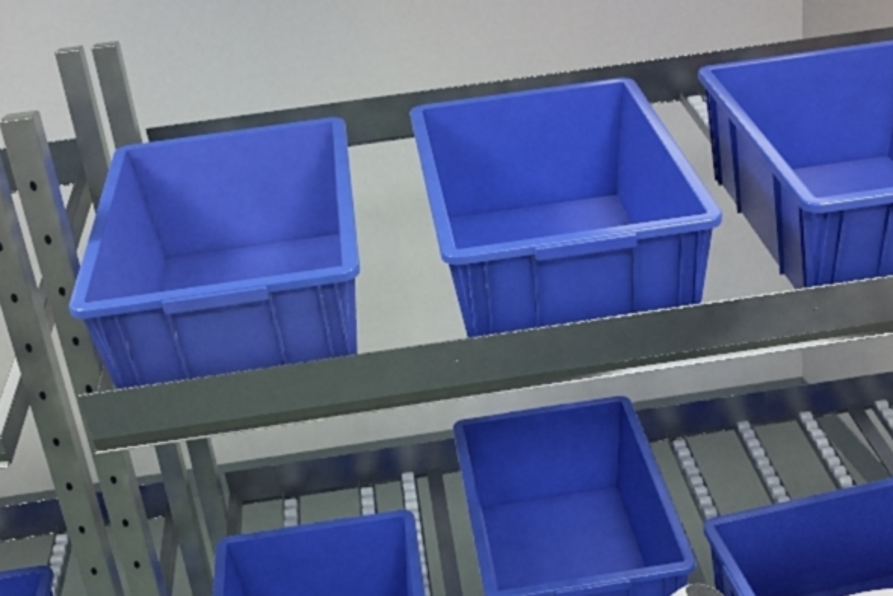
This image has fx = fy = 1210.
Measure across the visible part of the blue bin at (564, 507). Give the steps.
Physical size ≈ 36.8 cm
Edges: (476, 547), (673, 508)
Apparent size = √((673 − 476)² + (547 − 508)²) = 201 px
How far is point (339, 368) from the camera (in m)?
1.61
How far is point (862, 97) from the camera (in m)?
2.04
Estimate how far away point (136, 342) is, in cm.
158.1
